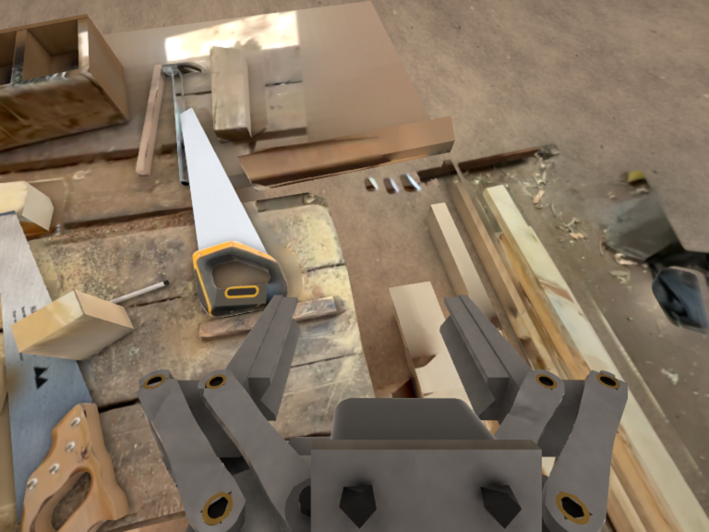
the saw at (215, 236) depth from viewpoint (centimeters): 53.8
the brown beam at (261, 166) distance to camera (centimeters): 61.8
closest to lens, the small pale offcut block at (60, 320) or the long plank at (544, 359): small pale offcut block
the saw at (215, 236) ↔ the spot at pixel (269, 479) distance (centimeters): 53.4
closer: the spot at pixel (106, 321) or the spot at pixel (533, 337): spot at pixel (106, 321)
